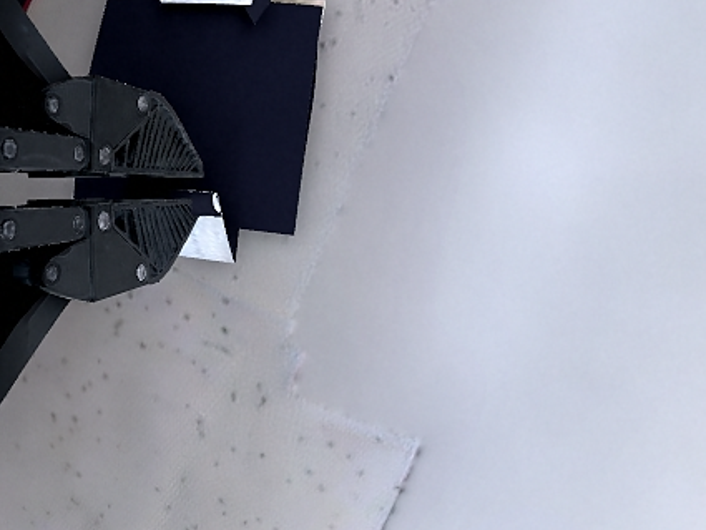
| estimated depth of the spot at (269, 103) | 21.8 centimetres |
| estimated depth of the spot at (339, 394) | 23.6 centimetres |
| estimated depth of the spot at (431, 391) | 23.5 centimetres |
